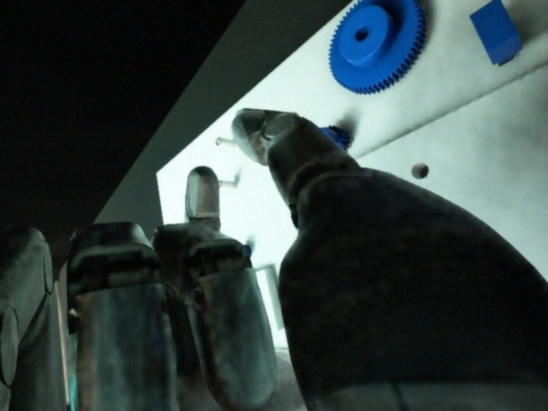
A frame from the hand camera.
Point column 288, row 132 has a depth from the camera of 9.7 centimetres.
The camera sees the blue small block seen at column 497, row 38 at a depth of 13.9 centimetres.
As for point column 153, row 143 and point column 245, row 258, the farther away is point column 153, row 143.
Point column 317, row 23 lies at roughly 24.8 centimetres from the camera.
